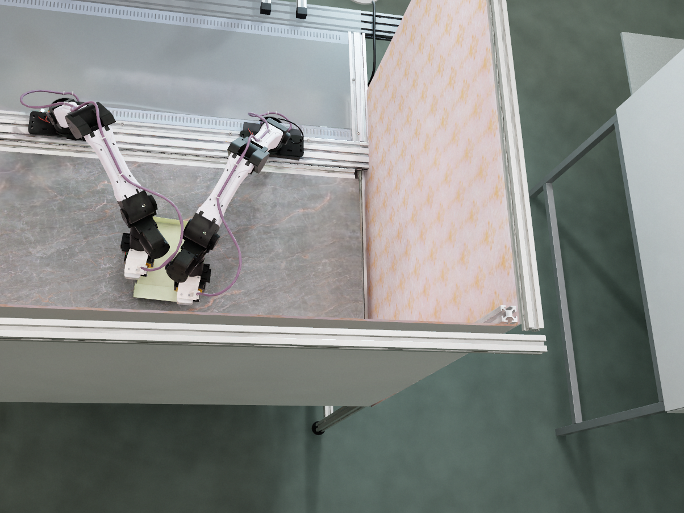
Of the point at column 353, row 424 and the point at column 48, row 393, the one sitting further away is the point at column 353, row 424.
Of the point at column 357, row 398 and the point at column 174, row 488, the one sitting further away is the point at column 174, row 488.
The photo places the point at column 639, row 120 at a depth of two hundred seventy-one centimetres.
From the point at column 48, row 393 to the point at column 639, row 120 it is two hundred eight centimetres.
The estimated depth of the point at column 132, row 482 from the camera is two hundred seventy-five centimetres.
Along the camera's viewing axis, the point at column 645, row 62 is two hundred ninety centimetres out.
